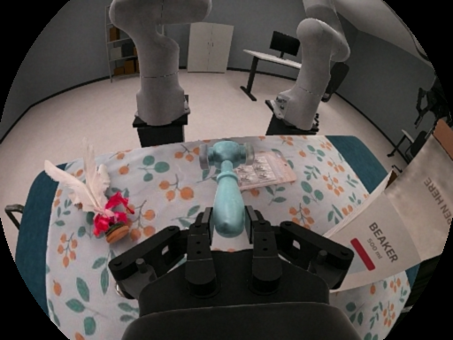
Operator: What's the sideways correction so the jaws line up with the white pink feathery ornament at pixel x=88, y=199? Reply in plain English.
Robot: Compared with the fingertips, the white pink feathery ornament at pixel x=88, y=199 sits off to the side by 22.5 cm to the left.
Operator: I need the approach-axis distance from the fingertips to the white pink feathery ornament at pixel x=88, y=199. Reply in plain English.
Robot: The fingertips would draw level with the white pink feathery ornament at pixel x=88, y=199 after a forward move of 4.1 cm.
